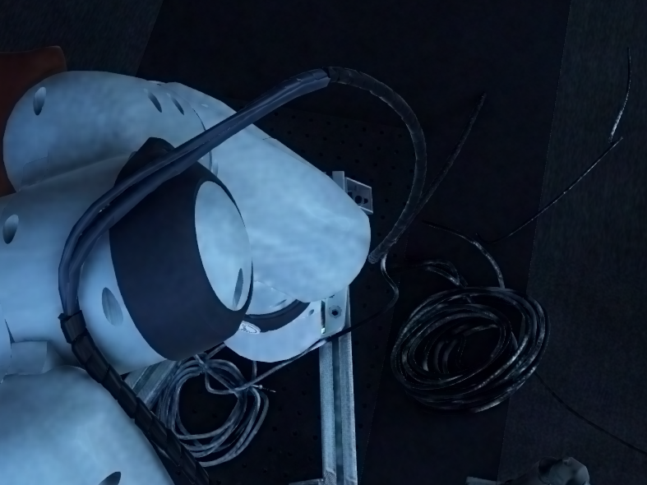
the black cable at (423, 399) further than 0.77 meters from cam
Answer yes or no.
Yes.
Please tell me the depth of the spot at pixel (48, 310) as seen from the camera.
0.446 meters.
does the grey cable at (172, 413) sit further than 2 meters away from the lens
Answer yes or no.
No.
